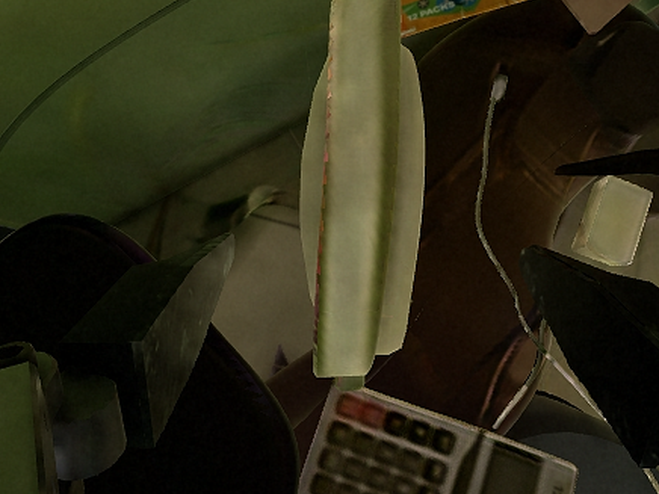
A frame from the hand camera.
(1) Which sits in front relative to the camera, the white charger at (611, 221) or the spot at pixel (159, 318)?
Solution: The spot at pixel (159, 318).
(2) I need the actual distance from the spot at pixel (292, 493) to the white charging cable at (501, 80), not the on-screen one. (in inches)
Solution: Approx. 13.2 inches.
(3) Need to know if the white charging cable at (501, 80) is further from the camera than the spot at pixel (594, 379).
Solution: Yes.
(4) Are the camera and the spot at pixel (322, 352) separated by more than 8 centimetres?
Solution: Yes.
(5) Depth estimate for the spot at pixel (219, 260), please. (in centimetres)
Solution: Approx. 11.6 centimetres.
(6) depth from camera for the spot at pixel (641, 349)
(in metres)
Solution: Approx. 0.077 metres.
